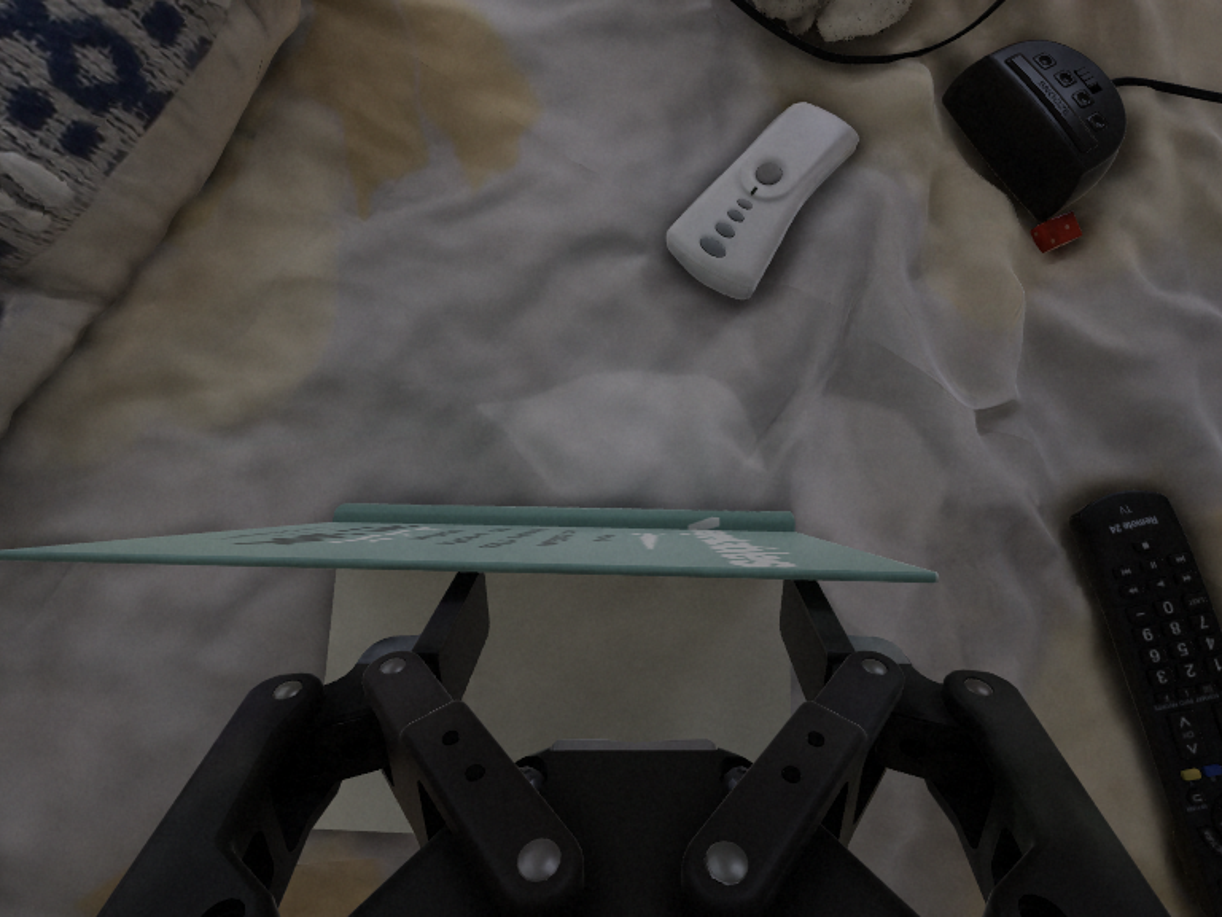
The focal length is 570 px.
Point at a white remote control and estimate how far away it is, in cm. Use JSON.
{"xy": [747, 215], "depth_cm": 31.9}
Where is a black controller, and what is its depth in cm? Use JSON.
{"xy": [1055, 131], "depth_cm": 31.2}
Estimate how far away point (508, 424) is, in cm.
33.1
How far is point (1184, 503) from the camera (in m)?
0.307
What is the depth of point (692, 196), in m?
0.343
